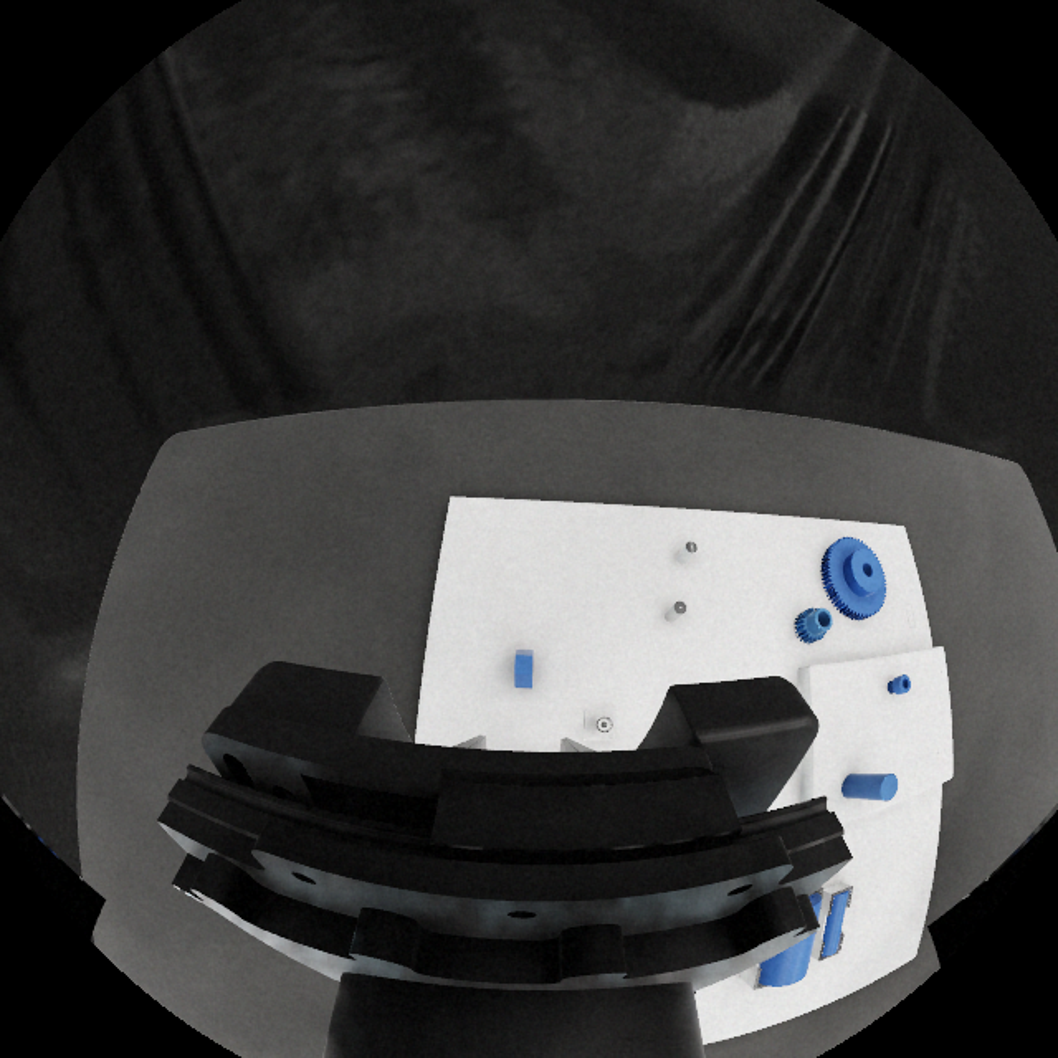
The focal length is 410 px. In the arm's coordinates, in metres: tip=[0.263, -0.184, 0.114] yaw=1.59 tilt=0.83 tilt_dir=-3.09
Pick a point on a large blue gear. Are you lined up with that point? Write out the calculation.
Large blue gear: pixel (853, 571)
Spot straight below the gripper: (526, 740)
Error right in the image: about 0.221 m
Error up in the image: about 0.092 m
Image right, in the arm's axes = (cos(yaw), sin(yaw)) = (cos(1.59), sin(1.59)) = (-0.019, 1.000)
Image up, in the arm's axes = (-sin(yaw), cos(yaw)) = (-1.000, -0.019)
Move = error right * image right + error up * image up = 0.221 * (-0.019, 1.000) + 0.092 * (-1.000, -0.019) = (-0.096, 0.219) m
Target = tip + move = (0.263, -0.184) + (-0.096, 0.219) = (0.167, 0.035) m
Distance to move = sqrt((-0.096)^2 + 0.219^2) = 0.239 m
Lined up (within 0.02 m)? 0.239 >= 0.02, so no
